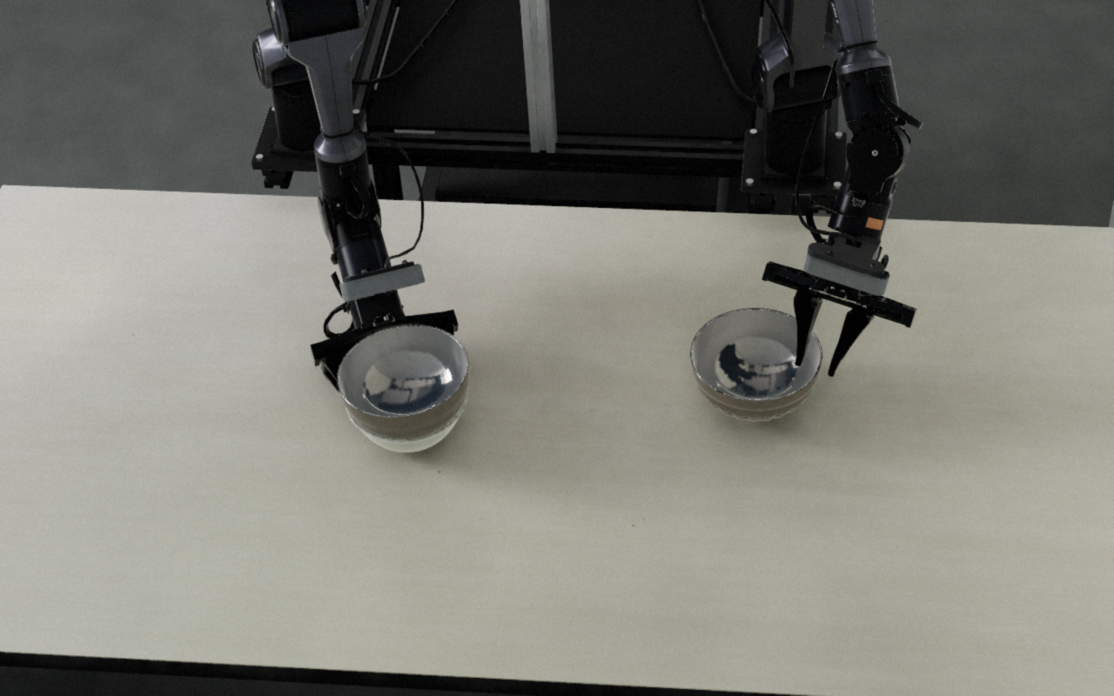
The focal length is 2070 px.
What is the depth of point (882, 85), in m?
2.118
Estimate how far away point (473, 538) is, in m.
2.155
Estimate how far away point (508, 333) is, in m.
2.367
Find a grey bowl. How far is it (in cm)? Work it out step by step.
Pixel: (424, 374)
Endpoints: (337, 382), (469, 382)
Apparent size = 469 - 337 = 132 px
Actual size ≈ 14.3 cm
Depth = focal length * actual size / apparent size = 2070 * 14.3 / 132 = 224.2 cm
